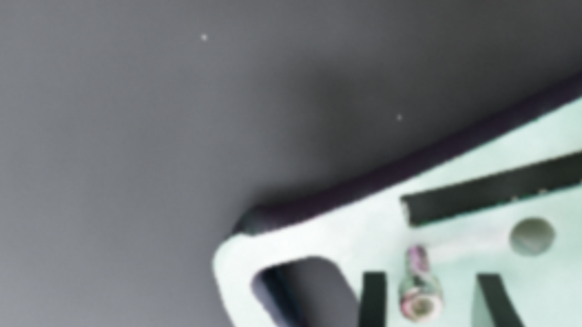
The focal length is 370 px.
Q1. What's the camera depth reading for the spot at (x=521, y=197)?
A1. Maybe 4.2 inches.

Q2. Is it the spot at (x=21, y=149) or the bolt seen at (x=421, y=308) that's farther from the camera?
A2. Probably the spot at (x=21, y=149).

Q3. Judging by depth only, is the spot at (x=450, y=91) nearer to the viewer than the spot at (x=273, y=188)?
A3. Yes.

